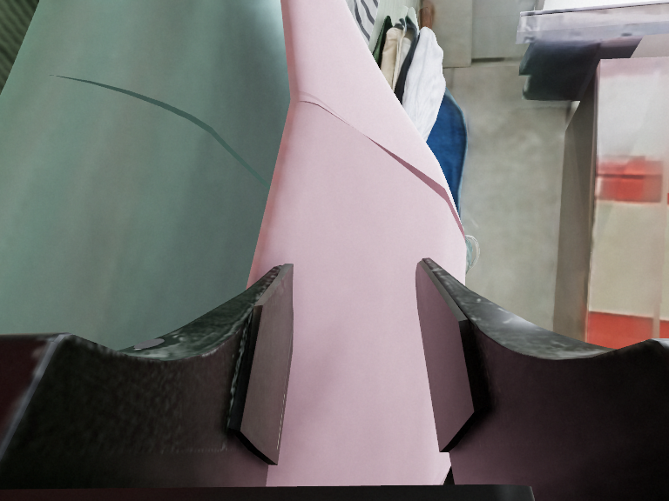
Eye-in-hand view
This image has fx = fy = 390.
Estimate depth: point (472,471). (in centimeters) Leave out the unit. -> 9.3
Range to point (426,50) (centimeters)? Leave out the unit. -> 87.2
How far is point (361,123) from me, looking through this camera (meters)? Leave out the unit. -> 0.170
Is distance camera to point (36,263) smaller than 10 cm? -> nope
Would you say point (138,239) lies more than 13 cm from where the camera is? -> yep
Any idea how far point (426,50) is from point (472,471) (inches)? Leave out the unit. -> 37.2
